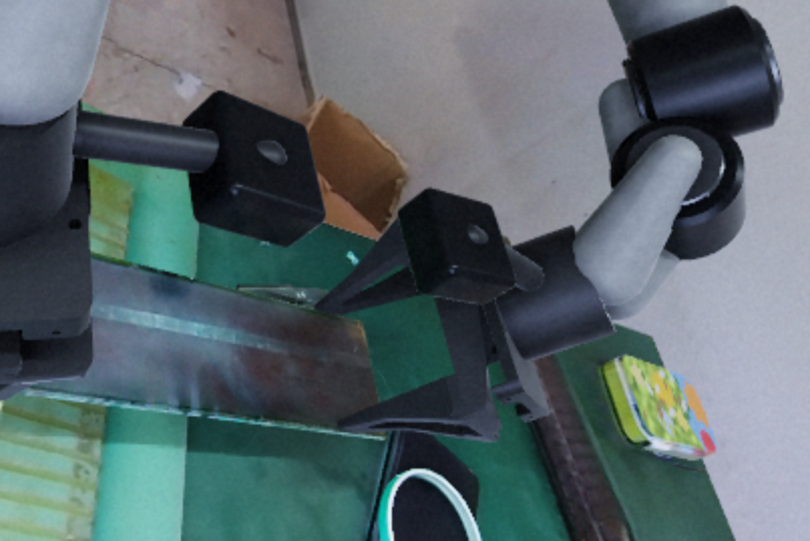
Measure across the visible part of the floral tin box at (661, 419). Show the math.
Actual size ≈ 9.3 cm
Endpoints: (638, 360), (676, 456)
Size in the image = √((676 − 638)² + (456 − 360)²) = 103 px
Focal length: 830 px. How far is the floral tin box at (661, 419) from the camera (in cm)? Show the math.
Distance from the camera = focal length × actual size / size in the image = 830 × 9.3 / 103 = 74.9 cm
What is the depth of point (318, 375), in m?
0.444
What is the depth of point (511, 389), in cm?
37.7
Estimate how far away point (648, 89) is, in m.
0.405
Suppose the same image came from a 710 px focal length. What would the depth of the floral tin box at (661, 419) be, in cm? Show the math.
Distance from the camera = focal length × actual size / size in the image = 710 × 9.3 / 103 = 64.1 cm
